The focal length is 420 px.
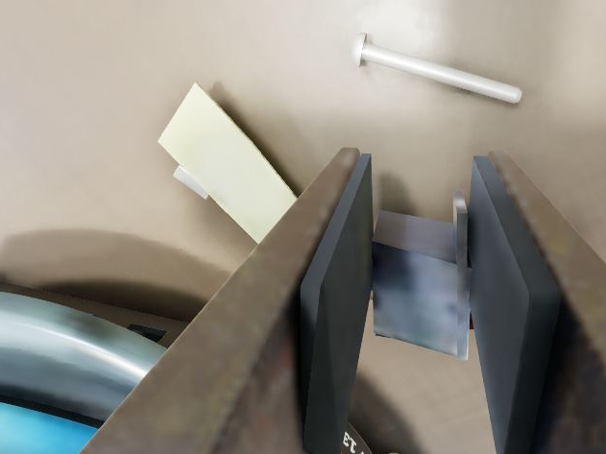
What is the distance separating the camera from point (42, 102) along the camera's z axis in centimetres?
13.3

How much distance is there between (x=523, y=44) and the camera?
90 millimetres

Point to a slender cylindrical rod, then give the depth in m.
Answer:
(456, 79), 0.093 m

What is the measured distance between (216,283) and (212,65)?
6.3 cm

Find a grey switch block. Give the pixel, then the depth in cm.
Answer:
[412,302], 8.9 cm

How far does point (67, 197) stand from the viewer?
0.143 m

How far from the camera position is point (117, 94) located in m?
0.126

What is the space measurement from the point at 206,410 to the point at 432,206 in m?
0.094

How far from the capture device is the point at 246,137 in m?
0.111

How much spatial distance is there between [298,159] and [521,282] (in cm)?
8.5

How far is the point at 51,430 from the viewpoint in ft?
0.329

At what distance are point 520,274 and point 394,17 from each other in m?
0.077

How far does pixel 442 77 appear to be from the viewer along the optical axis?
9.4cm

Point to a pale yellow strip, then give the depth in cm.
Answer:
[221,156], 11.5 cm

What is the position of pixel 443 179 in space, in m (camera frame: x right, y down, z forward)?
(0.039, -0.013, 0.108)

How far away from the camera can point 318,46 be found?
0.105m

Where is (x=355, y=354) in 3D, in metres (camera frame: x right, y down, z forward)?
(0.010, 0.021, 0.069)
